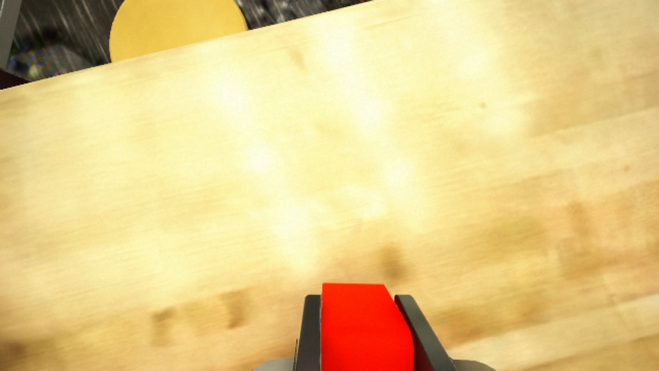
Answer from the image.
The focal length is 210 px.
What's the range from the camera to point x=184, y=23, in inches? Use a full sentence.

From where the picture was taken, point x=184, y=23 is about 18.2 inches away.

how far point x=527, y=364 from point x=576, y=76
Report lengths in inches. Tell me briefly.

Straight-line distance, point x=527, y=364 to point x=576, y=76: 8.2 inches.

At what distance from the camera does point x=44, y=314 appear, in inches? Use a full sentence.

The depth of point x=44, y=314 is 5.9 inches.

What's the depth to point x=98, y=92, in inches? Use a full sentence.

The picture puts point x=98, y=92 at a depth of 6.0 inches.

